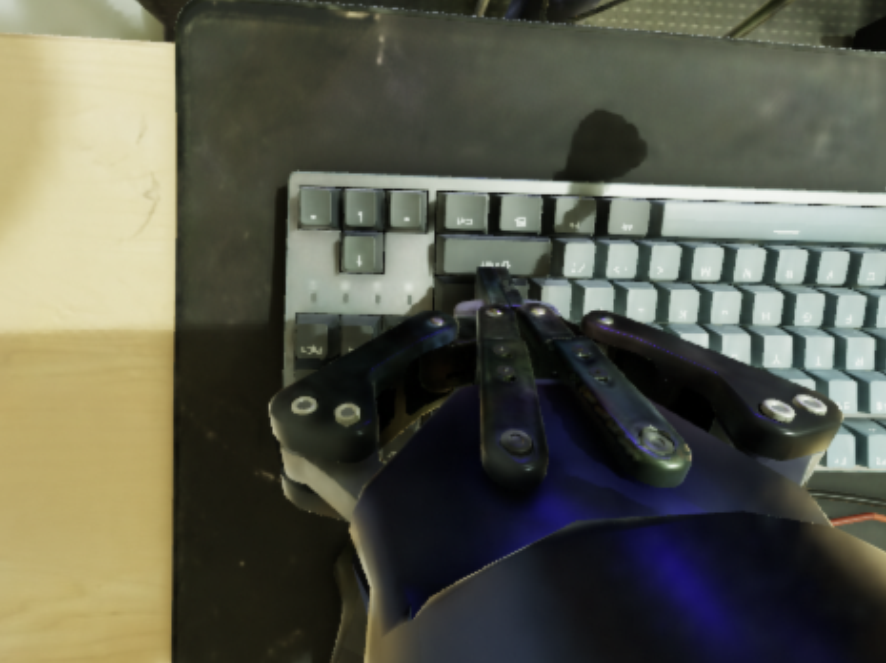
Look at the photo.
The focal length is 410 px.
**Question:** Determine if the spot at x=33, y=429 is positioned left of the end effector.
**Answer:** Yep.

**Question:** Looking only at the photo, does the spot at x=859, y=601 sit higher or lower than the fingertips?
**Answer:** Lower.

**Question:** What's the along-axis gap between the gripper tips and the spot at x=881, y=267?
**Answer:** 1.0 centimetres.

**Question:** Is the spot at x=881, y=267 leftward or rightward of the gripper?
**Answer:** Right.

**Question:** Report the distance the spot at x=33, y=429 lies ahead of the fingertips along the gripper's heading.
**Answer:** 0.7 centimetres.

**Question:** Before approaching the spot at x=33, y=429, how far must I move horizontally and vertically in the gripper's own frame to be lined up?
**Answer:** Left by 22.9 centimetres and down by 8.2 centimetres.

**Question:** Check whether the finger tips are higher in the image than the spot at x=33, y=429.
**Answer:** Yep.

